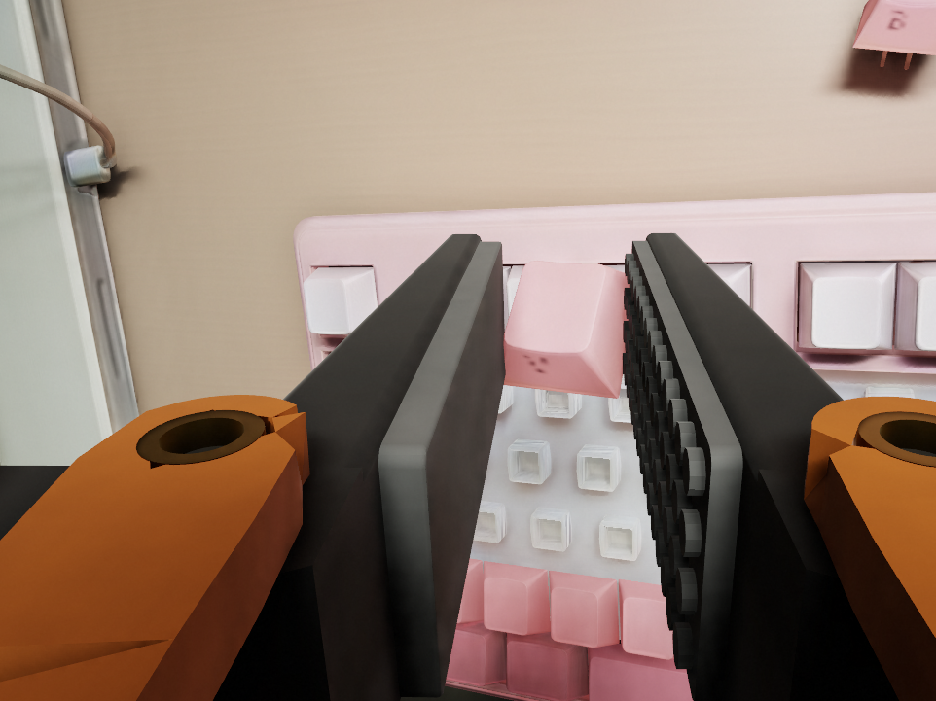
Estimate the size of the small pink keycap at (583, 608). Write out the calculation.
Real size ~ 1.7 cm
Opposite edges: (583, 574), (585, 646)
Size in the image = sqrt((585 - 583)**2 + (646 - 574)**2) = 72 px
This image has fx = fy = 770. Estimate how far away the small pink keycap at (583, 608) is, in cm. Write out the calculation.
Depth = focal length * real size / size in the image = 770 * 1.7 / 72 = 18.2 cm
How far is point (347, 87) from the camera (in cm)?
22.8
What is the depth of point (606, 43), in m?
0.199
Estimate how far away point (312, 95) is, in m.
0.233
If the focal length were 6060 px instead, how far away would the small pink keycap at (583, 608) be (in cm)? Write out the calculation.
Depth = focal length * real size / size in the image = 6060 * 1.7 / 72 = 143.1 cm
